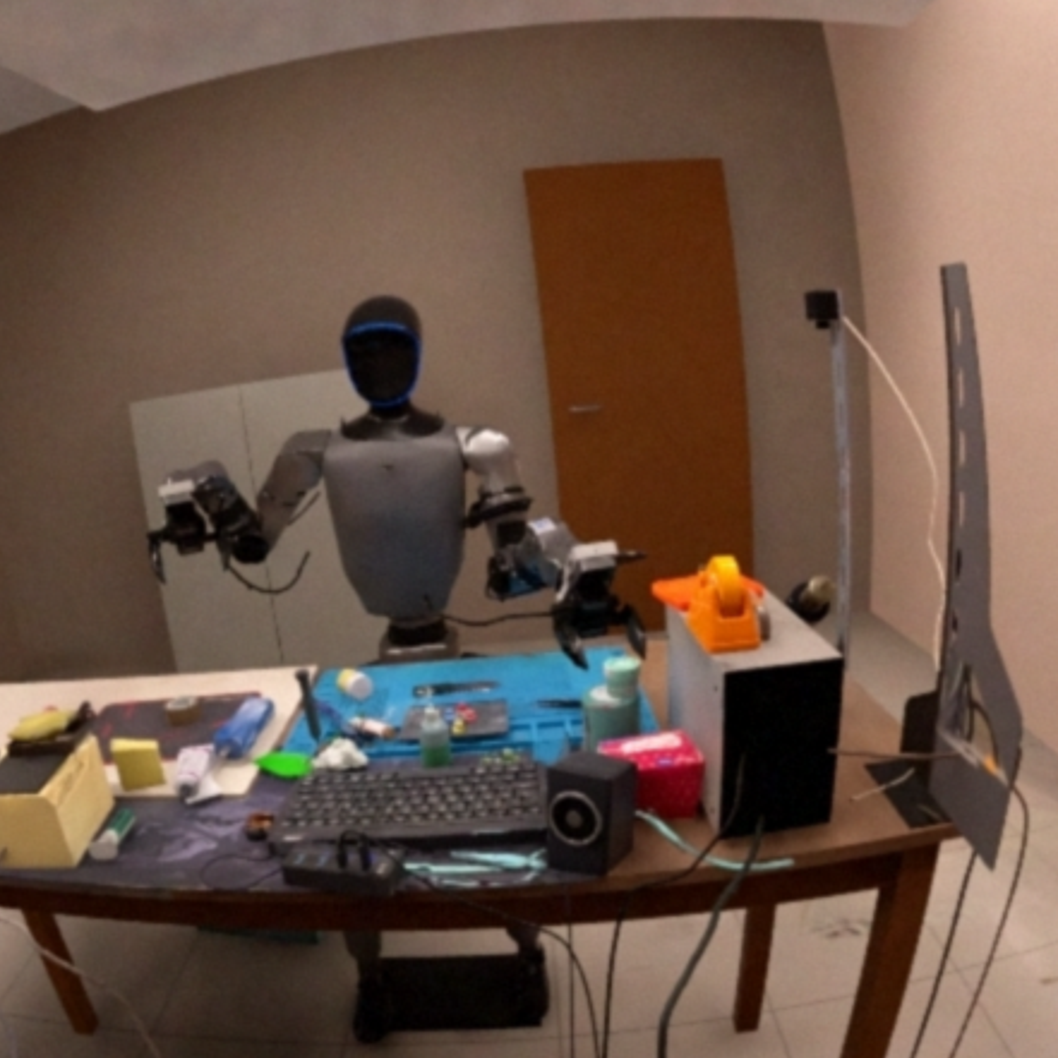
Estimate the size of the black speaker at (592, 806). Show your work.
Actual span ≈ 10.8 cm
Edge pixels: (592, 751), (592, 875)
Span in the image = 875 − 751 = 124 px
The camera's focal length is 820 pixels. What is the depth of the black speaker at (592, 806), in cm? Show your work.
Distance from the camera = focal length × actual span / span in the image = 820 × 10.8 / 124 = 71.4 cm
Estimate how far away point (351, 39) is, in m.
0.717
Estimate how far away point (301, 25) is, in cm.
66.3
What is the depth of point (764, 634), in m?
0.680
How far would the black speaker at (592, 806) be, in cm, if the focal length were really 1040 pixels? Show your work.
Distance from the camera = focal length × actual span / span in the image = 1040 × 10.8 / 124 = 90.6 cm
